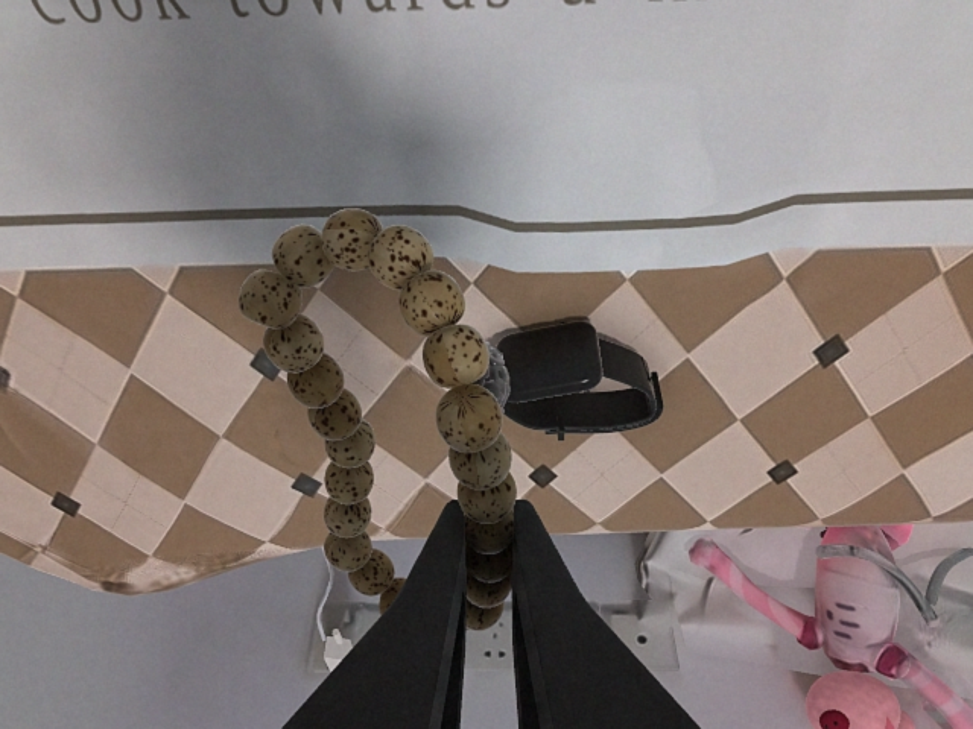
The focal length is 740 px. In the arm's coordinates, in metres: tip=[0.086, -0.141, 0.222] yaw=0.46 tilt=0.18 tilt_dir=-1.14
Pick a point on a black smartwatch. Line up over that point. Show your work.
Black smartwatch: at (551, 378)
Spot straight below the gripper: (489, 126)
Offset right in the image ≈ 0.024 m
Offset up in the image ≈ -0.085 m
Image right, in the arm's axes = (cos(yaw), sin(yaw)) = (cos(0.46), sin(0.46)) = (0.896, 0.444)
Image up, in the arm's axes = (-sin(yaw), cos(yaw)) = (-0.444, 0.896)
Move = offset right × image right + offset up × image up = 0.024 × (0.896, 0.444) + (-0.085) × (-0.444, 0.896) = (0.059, -0.066) m
Goal = tip + move = (0.086, -0.141) + (0.059, -0.066) = (0.145, -0.207) m
Distance to move = √(0.059² + (-0.066)²) = 0.089 m
Already lined up (within 0.02 m)? 0.089 ≥ 0.02, so no
